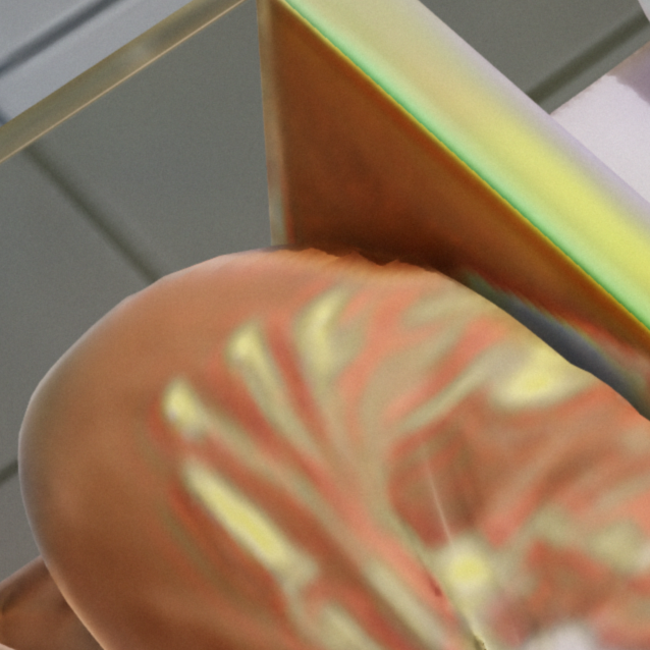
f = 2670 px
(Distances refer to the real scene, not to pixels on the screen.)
dist the spot at (x=458, y=588) to the spot at (x=484, y=585) ... 0.4cm
camera-to-spot at (x=79, y=50) distance ... 149.3cm
the spot at (x=283, y=559) depth ... 38.7cm
front-most of the spot at (x=464, y=566), the spot at (x=591, y=147) ... the spot at (x=464, y=566)
the spot at (x=458, y=588) depth ... 37.0cm
estimated 3D distance, the spot at (x=283, y=559) to the spot at (x=499, y=551) ... 3.5cm
